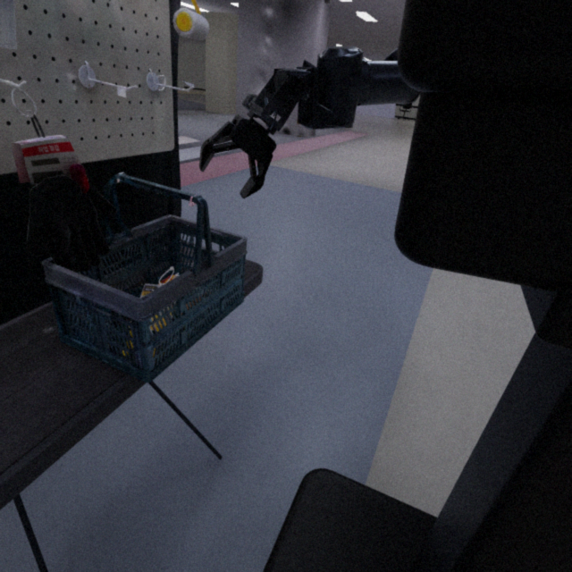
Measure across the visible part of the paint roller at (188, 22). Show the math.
Physical span ≈ 6.8 cm
Opposite edges: (181, 8), (199, 40)
Span in pixels = √((199 - 181)² + (40 - 8)²) = 37 px
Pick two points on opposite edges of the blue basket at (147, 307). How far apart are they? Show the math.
Physical span ≈ 31.8 cm
Opposite edges: (84, 352), (207, 203)
Span in pixels = √((207 - 84)² + (352 - 203)²) = 193 px
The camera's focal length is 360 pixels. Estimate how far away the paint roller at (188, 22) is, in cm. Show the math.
Depth = focal length × physical span / span in pixels = 360 × 6.8 / 37 = 66.2 cm
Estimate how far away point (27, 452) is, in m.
0.449
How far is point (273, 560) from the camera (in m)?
0.817
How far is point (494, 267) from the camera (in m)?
0.292
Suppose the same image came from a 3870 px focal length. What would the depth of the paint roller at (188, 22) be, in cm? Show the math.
Depth = focal length × physical span / span in pixels = 3870 × 6.8 / 37 = 711.2 cm
